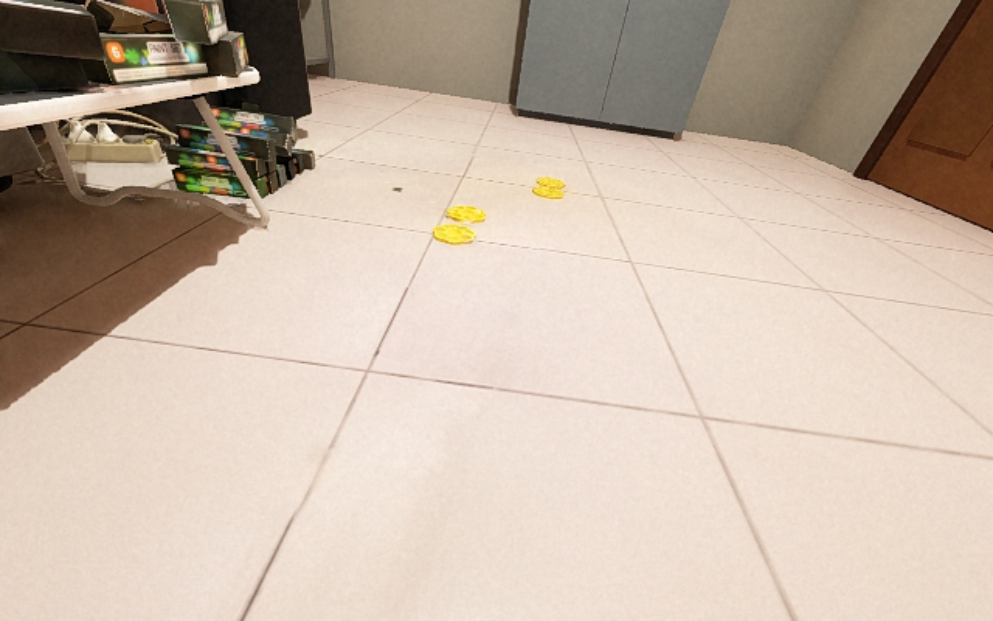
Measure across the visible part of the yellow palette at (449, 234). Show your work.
Real span ~ 9.1 cm
Edge pixels: (433, 234), (476, 234)
Span in the image = 476 - 433 = 43 px
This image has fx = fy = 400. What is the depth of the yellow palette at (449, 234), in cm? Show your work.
Depth = focal length * real span / span in the image = 400 * 9.1 / 43 = 84.7 cm
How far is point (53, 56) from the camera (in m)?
0.357
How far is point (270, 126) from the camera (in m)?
0.902
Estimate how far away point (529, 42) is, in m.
1.940
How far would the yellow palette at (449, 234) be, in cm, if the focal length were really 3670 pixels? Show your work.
Depth = focal length * real span / span in the image = 3670 * 9.1 / 43 = 776.7 cm
